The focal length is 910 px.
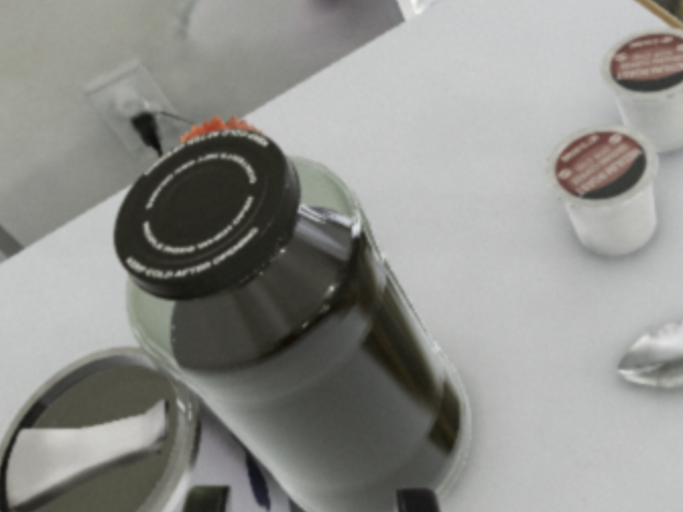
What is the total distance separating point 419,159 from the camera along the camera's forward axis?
522mm

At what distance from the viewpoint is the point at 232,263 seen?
27.9cm

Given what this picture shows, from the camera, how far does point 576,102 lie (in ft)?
1.65

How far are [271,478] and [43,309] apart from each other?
0.22 meters

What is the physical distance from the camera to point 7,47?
0.91m

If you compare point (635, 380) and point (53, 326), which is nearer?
point (635, 380)

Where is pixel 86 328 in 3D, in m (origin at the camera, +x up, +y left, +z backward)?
(-0.041, 0.150, -0.541)

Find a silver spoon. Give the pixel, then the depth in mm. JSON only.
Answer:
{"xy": [671, 350], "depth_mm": 401}

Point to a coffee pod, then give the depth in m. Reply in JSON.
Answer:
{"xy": [657, 108], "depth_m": 0.435}

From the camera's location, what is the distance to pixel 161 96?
1.02 meters

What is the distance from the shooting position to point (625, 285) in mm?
429

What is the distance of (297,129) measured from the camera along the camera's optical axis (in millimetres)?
575

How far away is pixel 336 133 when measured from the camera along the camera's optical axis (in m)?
0.56

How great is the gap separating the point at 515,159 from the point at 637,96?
84mm

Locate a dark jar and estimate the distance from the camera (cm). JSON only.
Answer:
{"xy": [271, 360], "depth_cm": 29.4}

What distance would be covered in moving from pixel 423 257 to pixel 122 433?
190mm

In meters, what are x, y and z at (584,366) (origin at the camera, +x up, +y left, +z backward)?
(-0.048, -0.107, -0.414)

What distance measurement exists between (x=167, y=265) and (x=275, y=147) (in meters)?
0.05
